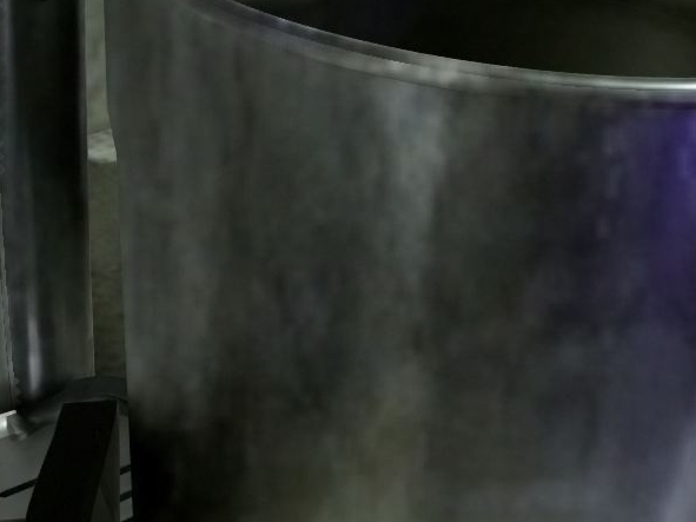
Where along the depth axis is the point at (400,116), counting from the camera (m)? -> 0.088
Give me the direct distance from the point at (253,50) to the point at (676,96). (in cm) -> 3.1
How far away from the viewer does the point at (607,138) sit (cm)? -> 8.7
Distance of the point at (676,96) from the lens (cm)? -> 8.6
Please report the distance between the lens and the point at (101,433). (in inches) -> 5.6
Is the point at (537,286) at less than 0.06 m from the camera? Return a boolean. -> false
